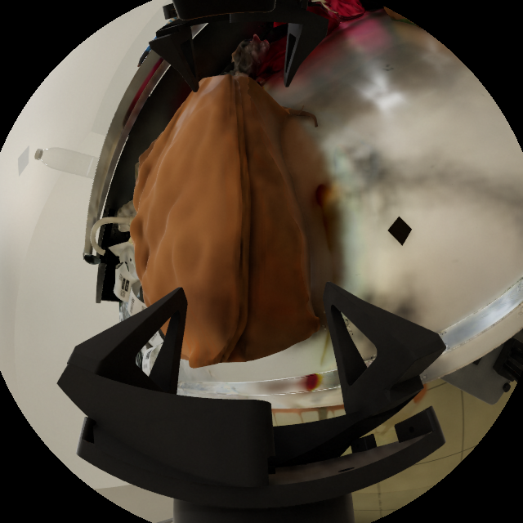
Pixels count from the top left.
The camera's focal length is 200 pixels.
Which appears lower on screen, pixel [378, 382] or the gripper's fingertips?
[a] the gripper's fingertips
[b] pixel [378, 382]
[b]
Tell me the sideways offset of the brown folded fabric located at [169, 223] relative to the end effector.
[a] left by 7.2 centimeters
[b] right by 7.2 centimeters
[a]
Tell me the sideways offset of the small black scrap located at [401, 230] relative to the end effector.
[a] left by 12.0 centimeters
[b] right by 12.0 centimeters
[b]
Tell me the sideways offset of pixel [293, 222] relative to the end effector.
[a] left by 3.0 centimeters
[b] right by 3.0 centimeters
[b]
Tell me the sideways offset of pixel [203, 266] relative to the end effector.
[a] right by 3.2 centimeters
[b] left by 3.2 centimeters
[b]
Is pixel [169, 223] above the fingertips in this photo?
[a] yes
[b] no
[a]
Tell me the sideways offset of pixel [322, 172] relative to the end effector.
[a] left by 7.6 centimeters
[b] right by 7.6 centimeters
[b]
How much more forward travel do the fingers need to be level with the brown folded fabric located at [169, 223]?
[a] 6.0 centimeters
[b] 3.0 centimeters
[a]
